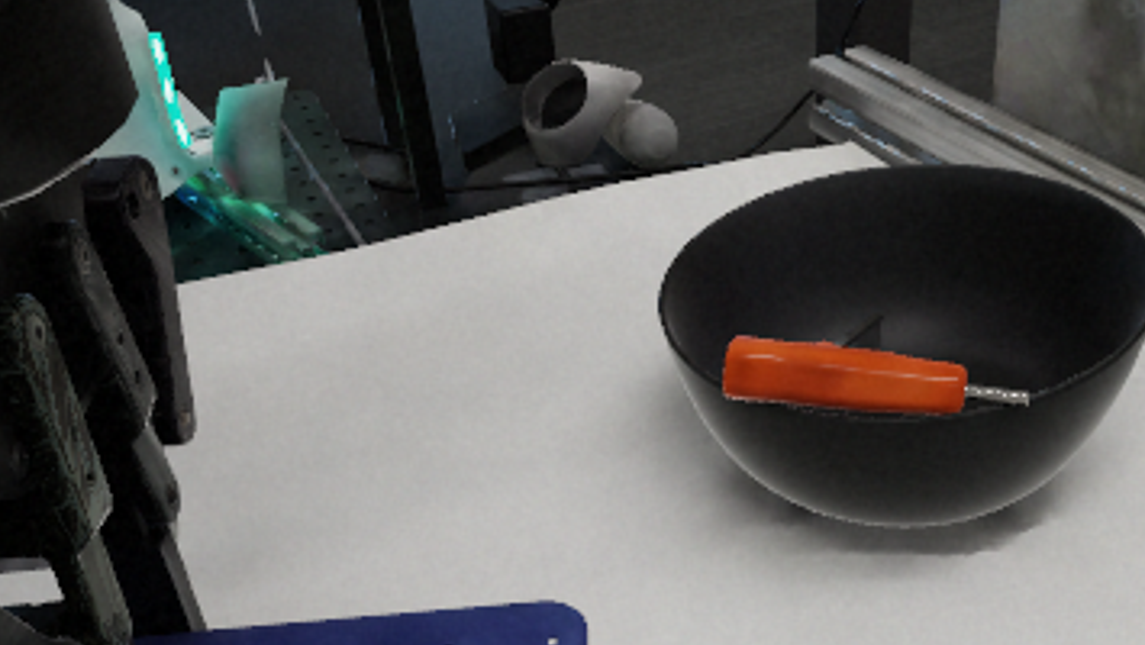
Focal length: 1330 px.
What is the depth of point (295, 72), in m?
1.05
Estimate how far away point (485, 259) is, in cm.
59.1
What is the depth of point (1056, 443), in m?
0.41
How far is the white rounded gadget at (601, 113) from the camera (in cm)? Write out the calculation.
Physical size ≈ 10.0 cm
Edges: (519, 111), (670, 116)
Apparent size = √((670 − 519)² + (116 − 111)²) = 151 px
Depth = focal length × physical size ÷ apparent size = 1330 × 10.0 ÷ 151 = 88.1 cm
